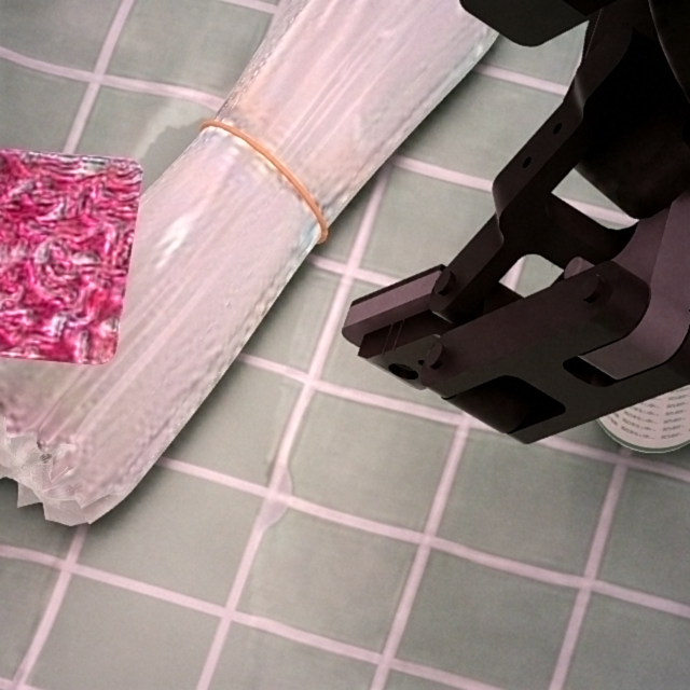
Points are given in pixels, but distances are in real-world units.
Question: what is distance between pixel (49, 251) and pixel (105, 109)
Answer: around 171 millimetres

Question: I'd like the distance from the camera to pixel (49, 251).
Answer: around 640 millimetres

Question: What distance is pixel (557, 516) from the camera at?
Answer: around 741 millimetres

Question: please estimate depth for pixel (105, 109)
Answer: around 803 millimetres

